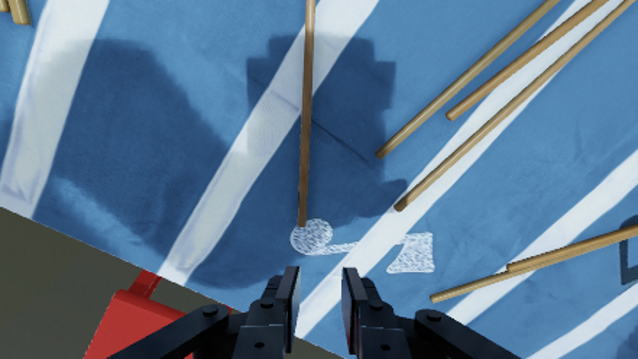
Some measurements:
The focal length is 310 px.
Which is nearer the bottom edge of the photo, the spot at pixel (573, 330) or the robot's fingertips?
the spot at pixel (573, 330)
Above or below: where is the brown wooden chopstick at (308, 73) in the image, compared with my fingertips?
above
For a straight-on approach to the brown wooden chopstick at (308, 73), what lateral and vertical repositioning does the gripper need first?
8 millimeters to the left / 119 millimeters up
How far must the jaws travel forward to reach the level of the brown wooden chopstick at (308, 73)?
~71 millimeters
